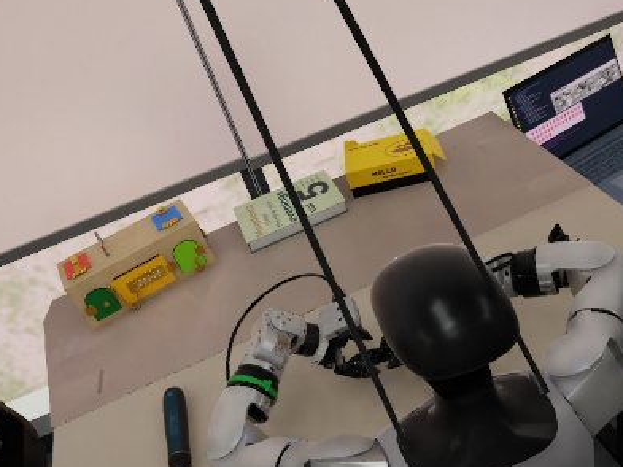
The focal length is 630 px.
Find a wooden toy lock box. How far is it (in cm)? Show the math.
Location: (113, 278)
Endpoints: (70, 298), (197, 223)
Size in the image = sqrt((197 - 70)^2 + (298 - 223)^2) = 147 px
Physical size: about 30.4 cm
Distance from the camera = focal length * physical size / size in the image = 630 * 30.4 / 147 = 130.3 cm
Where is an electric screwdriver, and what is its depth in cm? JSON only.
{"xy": [175, 464], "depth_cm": 100.6}
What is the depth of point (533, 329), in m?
1.070
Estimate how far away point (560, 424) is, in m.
0.596
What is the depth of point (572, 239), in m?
1.209
